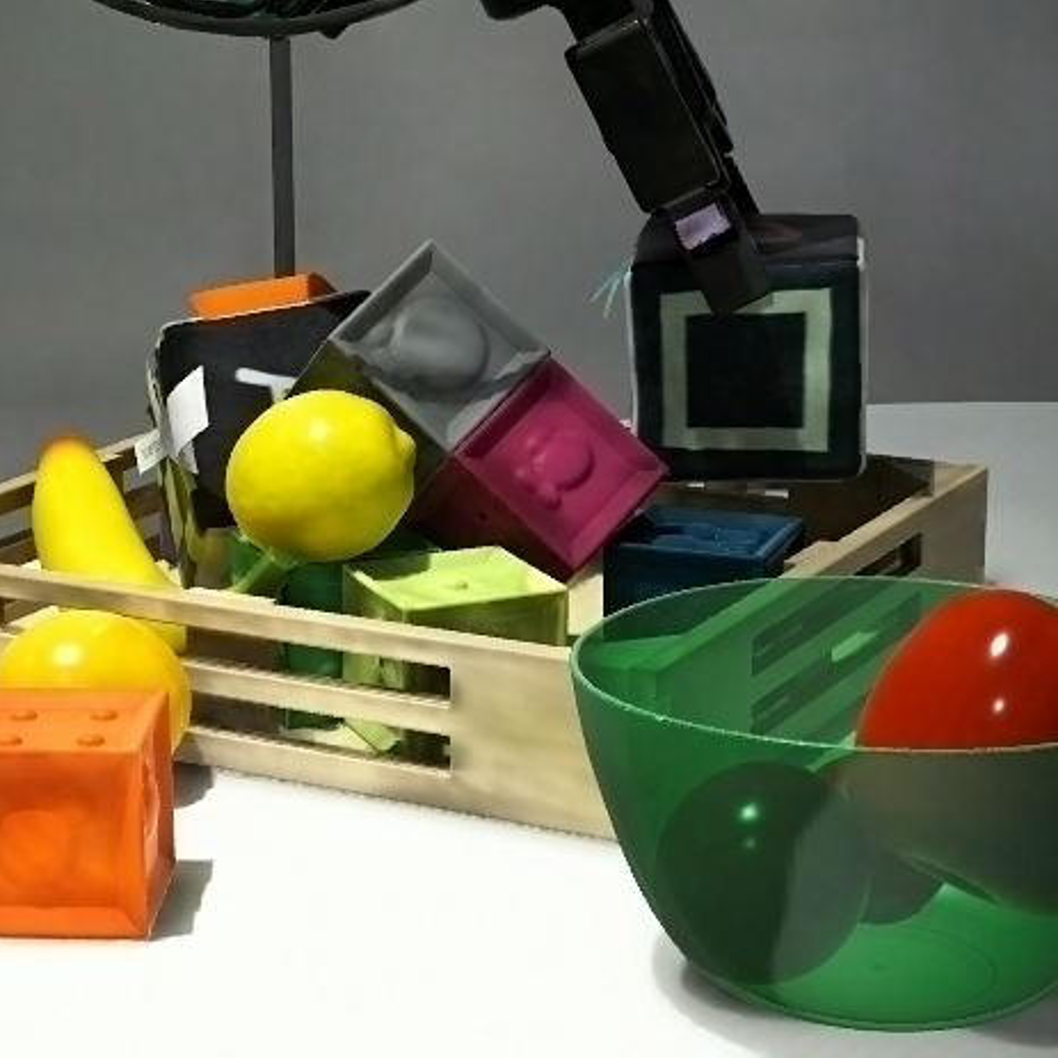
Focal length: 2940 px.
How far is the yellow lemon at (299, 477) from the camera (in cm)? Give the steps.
Physical size: about 5.8 cm
Edge pixels: (226, 477), (413, 477)
Apparent size = 413 - 226 = 187 px
Depth = focal length * physical size / apparent size = 2940 * 5.8 / 187 = 91.2 cm
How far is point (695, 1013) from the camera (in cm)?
72.3
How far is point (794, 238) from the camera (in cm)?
100.1
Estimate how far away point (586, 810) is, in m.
0.84
